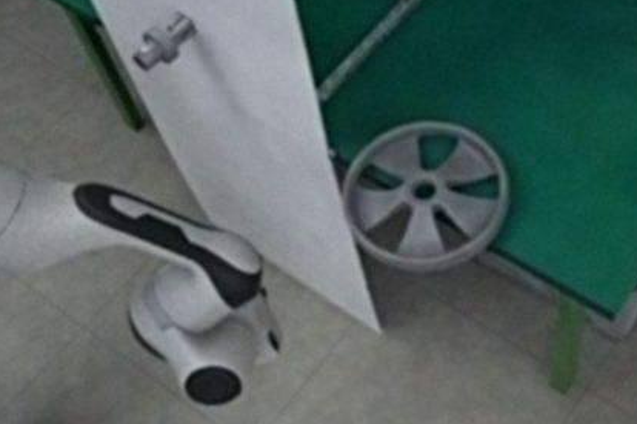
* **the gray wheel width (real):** 1.0 feet.
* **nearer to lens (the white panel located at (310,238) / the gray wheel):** The gray wheel.
